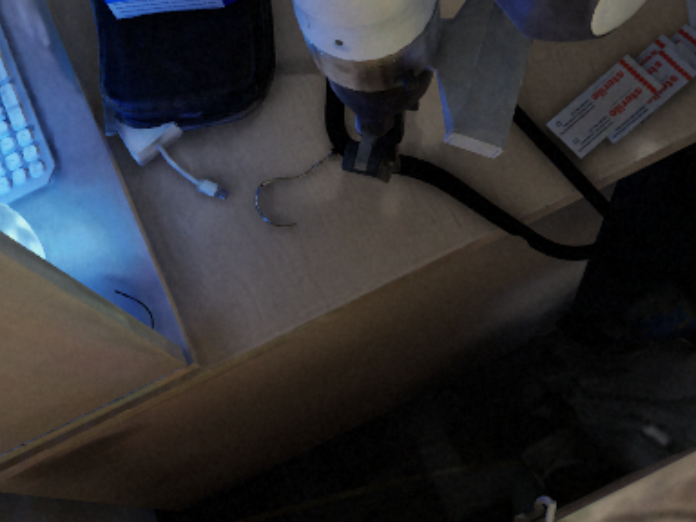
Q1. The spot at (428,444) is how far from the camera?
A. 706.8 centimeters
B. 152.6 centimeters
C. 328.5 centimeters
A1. B. 152.6 centimeters

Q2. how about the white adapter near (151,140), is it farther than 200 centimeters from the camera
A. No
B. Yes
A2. A. No

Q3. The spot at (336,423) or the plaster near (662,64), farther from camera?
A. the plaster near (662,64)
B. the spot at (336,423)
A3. B. the spot at (336,423)

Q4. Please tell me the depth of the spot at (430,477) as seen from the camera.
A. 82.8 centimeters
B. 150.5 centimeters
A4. B. 150.5 centimeters

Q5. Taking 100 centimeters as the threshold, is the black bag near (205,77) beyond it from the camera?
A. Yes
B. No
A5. B. No

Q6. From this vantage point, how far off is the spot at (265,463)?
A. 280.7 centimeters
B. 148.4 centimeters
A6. B. 148.4 centimeters

